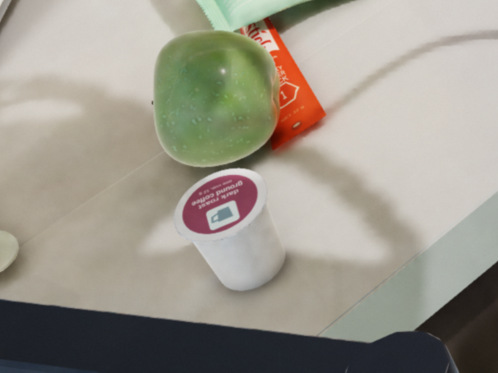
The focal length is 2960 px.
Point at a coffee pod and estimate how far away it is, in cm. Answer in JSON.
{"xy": [226, 200], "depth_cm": 148.1}
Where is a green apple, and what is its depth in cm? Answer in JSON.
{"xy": [214, 84], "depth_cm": 153.4}
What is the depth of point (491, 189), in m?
1.488
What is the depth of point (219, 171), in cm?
150.1
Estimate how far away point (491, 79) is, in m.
1.552
